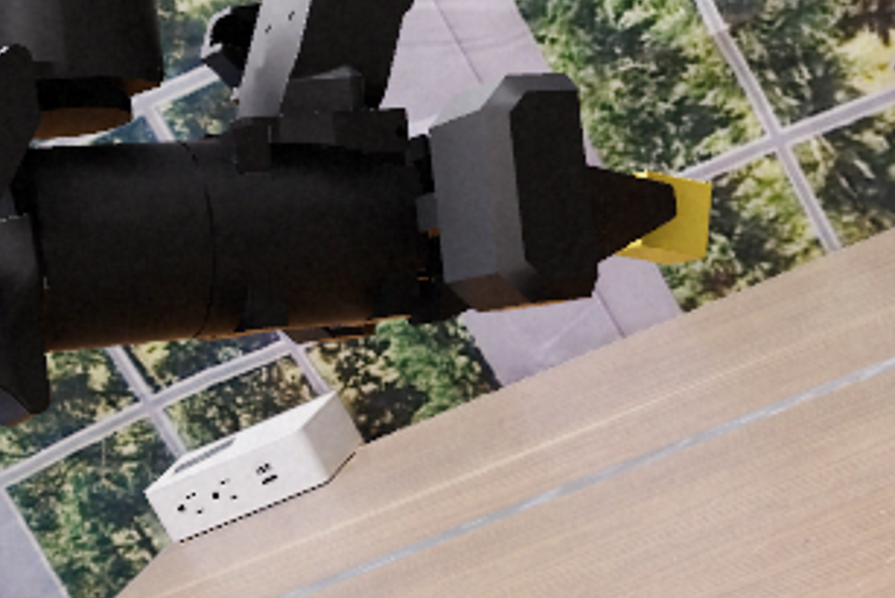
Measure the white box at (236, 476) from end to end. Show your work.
True size ≈ 15.5 cm
Edge pixels: (154, 511), (355, 426)
Size in the image = √((355 - 154)² + (511 - 426)²) = 218 px
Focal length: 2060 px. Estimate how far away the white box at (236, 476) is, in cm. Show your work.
Distance from the camera = focal length · true size / size in the image = 2060 · 15.5 / 218 = 146.5 cm
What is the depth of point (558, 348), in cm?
144.8
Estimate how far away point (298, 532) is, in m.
1.353
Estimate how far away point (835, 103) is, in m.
1.325
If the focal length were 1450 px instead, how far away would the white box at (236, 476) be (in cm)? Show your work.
Distance from the camera = focal length · true size / size in the image = 1450 · 15.5 / 218 = 103.1 cm
